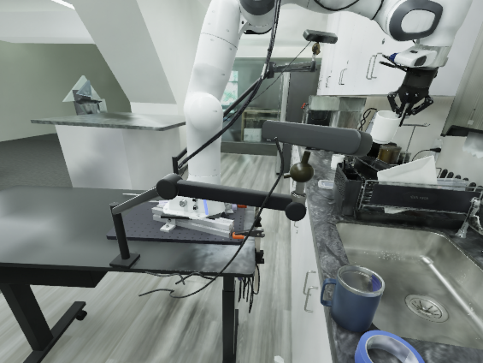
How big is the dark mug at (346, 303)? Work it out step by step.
True size ~ 13.4 cm
Edges: (338, 325), (361, 266)
Apparent size = sqrt((361 - 338)**2 + (325 - 266)**2) = 63 px
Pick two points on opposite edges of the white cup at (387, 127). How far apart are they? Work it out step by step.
True size ~ 7.8 cm
Edges: (373, 122), (395, 131)
Apparent size = sqrt((395 - 373)**2 + (131 - 122)**2) = 24 px
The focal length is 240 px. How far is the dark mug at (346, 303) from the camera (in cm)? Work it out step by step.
Distance = focal length * true size / apparent size = 240 * 13.4 / 63 = 51.0 cm
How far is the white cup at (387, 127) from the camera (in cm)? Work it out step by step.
Distance = focal length * true size / apparent size = 240 * 7.8 / 24 = 78.0 cm
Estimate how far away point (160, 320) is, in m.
1.566
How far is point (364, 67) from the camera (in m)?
1.446
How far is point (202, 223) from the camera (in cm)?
83.6
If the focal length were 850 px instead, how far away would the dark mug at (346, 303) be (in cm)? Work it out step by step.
Distance = focal length * true size / apparent size = 850 * 13.4 / 63 = 180.8 cm
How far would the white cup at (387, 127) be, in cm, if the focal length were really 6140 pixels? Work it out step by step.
Distance = focal length * true size / apparent size = 6140 * 7.8 / 24 = 1995.5 cm
